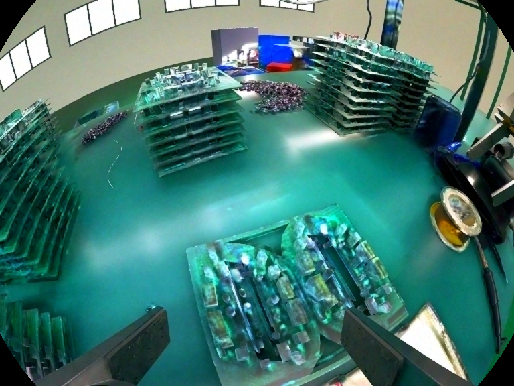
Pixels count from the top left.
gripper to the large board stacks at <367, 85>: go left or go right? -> right
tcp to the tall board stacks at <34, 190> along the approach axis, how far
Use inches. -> 2.5
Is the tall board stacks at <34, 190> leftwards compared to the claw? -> Yes.
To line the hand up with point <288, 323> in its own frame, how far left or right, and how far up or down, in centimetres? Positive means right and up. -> [2.7, -2.5]
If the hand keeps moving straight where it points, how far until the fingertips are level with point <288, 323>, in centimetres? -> 5.8
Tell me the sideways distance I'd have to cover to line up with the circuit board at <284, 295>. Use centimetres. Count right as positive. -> 2.2
